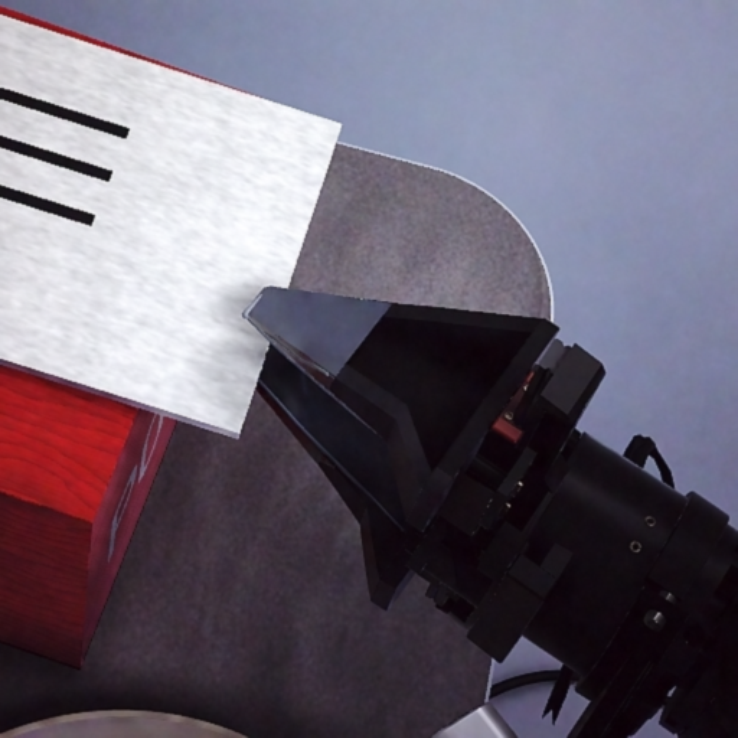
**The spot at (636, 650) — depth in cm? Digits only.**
48.4

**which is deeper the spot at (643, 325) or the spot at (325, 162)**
spot at (643, 325)

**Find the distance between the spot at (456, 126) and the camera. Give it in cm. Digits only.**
166.2

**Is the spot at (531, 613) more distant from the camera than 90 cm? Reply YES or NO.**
NO.

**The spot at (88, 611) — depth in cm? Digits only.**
58.4

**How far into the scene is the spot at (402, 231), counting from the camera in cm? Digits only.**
72.6

